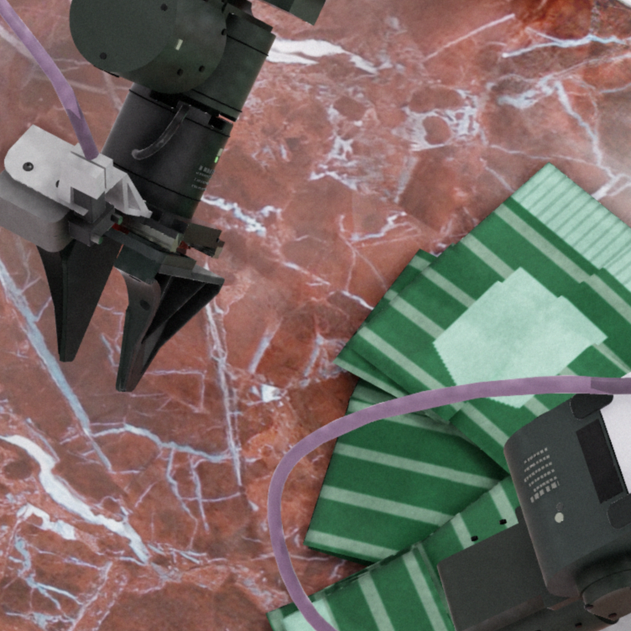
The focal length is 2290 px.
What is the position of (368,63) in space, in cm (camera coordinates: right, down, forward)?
(3.2, -15.1, 136.5)

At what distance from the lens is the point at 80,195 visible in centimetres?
108.0

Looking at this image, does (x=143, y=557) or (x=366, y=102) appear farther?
(x=366, y=102)

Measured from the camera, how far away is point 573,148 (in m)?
1.316

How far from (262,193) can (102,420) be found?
16.5cm

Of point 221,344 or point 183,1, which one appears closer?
point 183,1

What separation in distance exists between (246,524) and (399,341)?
132mm

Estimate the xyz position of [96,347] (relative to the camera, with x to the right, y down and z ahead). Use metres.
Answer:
(-0.126, 0.019, 1.318)

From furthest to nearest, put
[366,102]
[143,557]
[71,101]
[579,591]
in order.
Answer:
[366,102] > [143,557] > [71,101] > [579,591]

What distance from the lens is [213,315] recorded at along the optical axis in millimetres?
1313

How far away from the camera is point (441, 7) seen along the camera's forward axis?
137.2 centimetres

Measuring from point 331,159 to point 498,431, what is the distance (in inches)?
8.29

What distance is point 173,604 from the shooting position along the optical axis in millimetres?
1243

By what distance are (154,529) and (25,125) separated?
0.919ft

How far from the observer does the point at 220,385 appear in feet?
4.244

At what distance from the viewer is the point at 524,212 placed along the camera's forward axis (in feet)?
4.253

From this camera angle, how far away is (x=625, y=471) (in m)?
0.942

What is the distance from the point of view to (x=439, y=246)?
130.6 cm

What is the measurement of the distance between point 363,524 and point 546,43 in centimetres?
31.7

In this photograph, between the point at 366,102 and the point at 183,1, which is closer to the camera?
the point at 183,1

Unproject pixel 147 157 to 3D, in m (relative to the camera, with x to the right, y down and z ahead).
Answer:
(-0.085, -0.080, 1.158)

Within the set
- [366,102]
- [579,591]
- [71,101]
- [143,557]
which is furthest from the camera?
[366,102]

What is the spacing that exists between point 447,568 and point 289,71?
0.420 m
